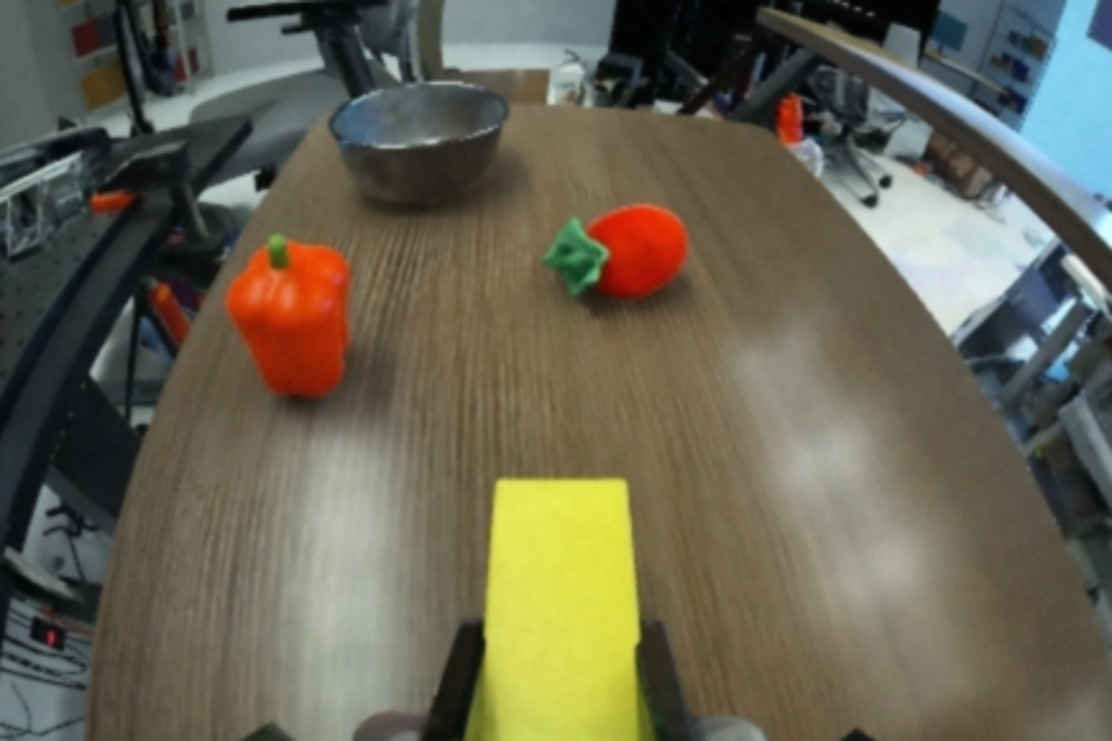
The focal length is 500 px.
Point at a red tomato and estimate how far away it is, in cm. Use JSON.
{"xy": [625, 259], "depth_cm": 22.5}
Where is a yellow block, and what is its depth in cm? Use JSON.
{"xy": [550, 696], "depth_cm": 7.3}
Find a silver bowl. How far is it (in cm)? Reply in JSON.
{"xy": [425, 129], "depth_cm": 34.7}
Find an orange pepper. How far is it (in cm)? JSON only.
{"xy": [313, 300], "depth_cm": 15.5}
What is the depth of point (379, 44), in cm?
101.6
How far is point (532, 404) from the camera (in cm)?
20.1
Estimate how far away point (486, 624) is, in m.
0.084
